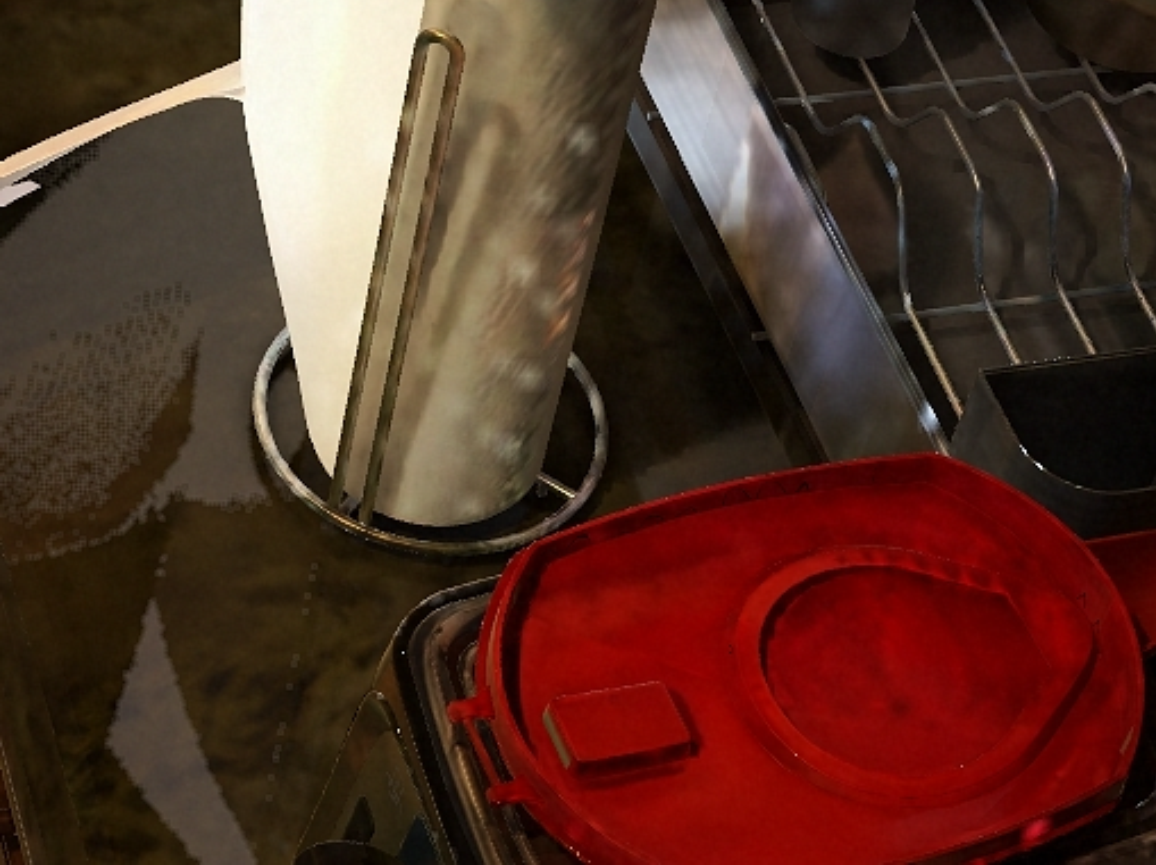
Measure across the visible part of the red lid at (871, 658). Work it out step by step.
True size ≈ 19.0 cm
Endpoints: (476, 658), (1148, 658)
Size in pixels = 1148 - 476 = 672 px
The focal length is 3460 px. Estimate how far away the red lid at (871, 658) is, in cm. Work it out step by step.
Depth = focal length × true size / size in pixels = 3460 × 19.0 / 672 = 97.8 cm
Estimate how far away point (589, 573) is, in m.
0.958
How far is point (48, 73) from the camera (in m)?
1.317
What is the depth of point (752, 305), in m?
1.276
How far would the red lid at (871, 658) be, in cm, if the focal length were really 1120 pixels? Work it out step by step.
Depth = focal length × true size / size in pixels = 1120 × 19.0 / 672 = 31.7 cm
